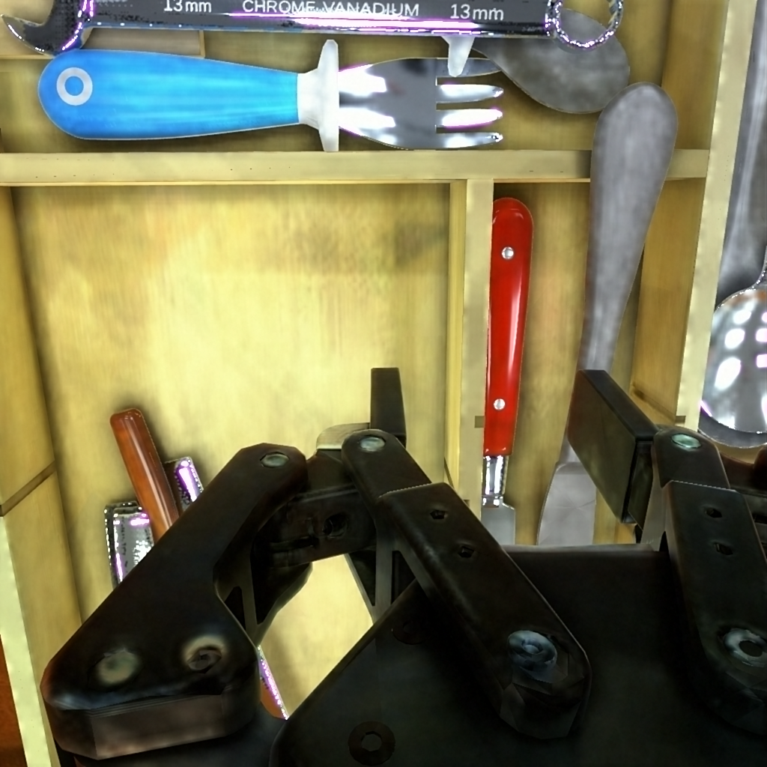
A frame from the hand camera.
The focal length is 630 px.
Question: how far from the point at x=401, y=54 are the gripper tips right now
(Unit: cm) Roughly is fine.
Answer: ~11 cm

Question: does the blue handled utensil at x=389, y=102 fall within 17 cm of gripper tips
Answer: Yes

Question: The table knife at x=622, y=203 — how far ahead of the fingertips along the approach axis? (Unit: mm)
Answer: ~17 mm

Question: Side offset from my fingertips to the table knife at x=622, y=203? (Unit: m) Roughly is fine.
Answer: 0.04 m to the right

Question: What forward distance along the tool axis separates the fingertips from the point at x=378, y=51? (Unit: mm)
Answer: ~63 mm

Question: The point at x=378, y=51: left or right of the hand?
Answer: Left

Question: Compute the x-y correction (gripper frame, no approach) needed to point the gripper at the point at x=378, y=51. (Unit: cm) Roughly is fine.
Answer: 3 cm to the left / 9 cm up

